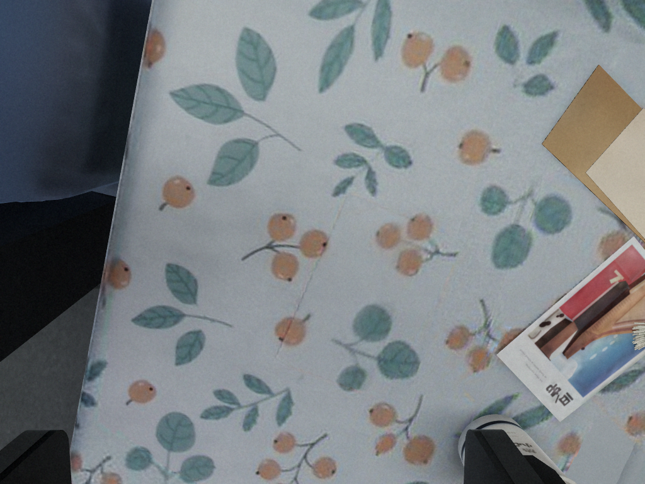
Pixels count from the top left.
At what distance from the camera does the postcard @ x=589, y=326 appear? -> 37.7 cm.
Find the distance between point x=159, y=439 and the camera. -> 38.0 cm.
What distance is there between the postcard @ x=589, y=326 and point x=159, y=439? -> 36.4 cm.
Can you tell how far point x=232, y=369 is from the camera? -> 36.9 cm.
